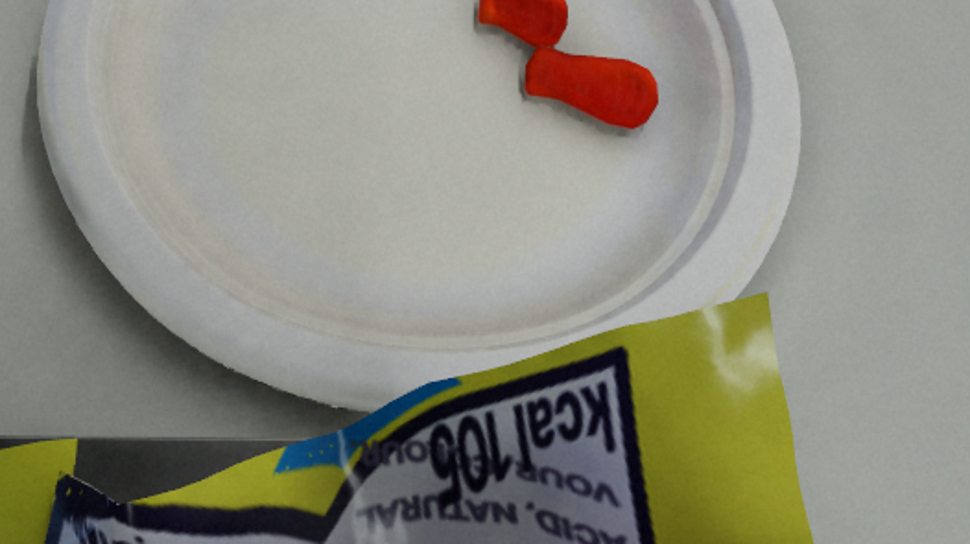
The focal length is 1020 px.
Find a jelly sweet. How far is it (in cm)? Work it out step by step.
Position in the image: (592, 89)
Endpoints: (523, 76), (657, 99)
Span in the image = sqrt((657 - 523)^2 + (99 - 76)^2) = 136 px
Real span: about 2.7 cm
Distance from the camera = focal length * real span / span in the image = 1020 * 2.7 / 136 = 20.2 cm
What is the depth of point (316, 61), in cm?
21.6
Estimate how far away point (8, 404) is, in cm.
17.9
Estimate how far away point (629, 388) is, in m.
0.083
